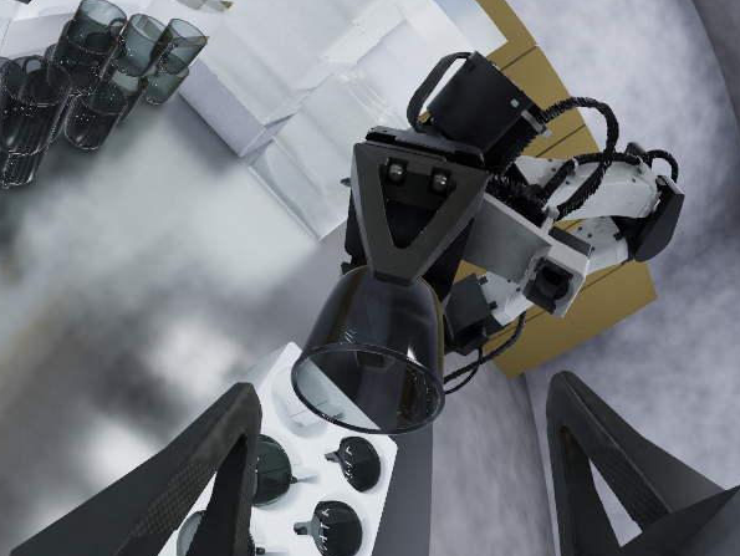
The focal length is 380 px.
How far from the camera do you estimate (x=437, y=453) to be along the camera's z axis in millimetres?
1826

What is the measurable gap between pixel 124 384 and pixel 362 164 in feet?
0.71

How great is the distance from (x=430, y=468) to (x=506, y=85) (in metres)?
0.44

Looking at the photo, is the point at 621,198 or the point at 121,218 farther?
the point at 621,198

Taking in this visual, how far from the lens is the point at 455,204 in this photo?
0.526ft

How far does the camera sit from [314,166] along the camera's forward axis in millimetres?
458

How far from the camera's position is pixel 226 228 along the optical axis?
0.39m

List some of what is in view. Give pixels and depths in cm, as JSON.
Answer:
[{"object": "stacked grey glass mug", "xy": [24, 123], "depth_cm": 14.6}]

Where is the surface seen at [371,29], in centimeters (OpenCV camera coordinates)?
(0.2, -34.8, 44.8)

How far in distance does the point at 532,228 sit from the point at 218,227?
311 mm

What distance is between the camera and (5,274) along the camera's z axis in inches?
6.75

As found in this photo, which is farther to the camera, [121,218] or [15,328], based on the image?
[121,218]

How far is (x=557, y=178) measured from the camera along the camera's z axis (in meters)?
0.29

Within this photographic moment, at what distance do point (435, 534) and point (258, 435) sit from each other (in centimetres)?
180.4

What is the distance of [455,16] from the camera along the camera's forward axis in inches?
19.95

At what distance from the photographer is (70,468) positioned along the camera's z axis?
15.6cm

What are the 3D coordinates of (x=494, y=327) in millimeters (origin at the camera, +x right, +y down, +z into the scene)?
(167, 67, 483)

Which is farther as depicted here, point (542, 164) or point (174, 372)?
point (542, 164)
